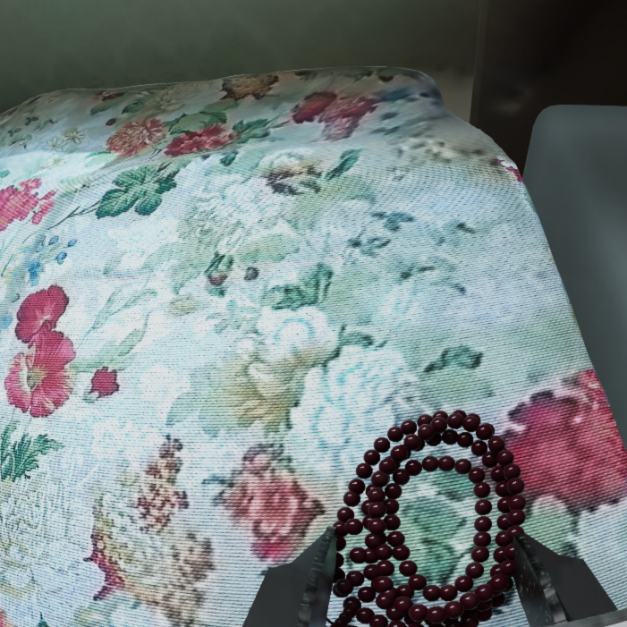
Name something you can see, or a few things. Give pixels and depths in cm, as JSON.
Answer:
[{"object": "dark red bead strand", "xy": [429, 426], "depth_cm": 14.6}]

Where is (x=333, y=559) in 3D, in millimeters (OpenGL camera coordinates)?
(3, -75, -127)

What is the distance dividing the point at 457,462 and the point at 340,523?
0.140 feet

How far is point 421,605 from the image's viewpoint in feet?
0.372

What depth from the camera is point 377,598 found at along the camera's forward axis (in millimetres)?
120

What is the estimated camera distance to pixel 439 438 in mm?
148

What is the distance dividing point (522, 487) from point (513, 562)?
0.024m

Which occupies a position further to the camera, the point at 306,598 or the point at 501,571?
the point at 501,571

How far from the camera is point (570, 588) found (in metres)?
0.085

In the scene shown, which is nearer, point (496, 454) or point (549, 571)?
point (549, 571)

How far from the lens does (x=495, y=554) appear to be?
0.121 metres

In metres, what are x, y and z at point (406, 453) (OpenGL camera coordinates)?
(0.028, -0.047, -0.144)

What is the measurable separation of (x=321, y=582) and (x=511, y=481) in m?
0.065

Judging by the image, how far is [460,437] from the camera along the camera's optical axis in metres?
0.146

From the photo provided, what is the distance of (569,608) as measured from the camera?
0.078 m

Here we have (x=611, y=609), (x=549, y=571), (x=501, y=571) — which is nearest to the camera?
(x=611, y=609)

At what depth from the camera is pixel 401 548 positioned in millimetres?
131

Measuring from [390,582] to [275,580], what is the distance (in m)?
0.039
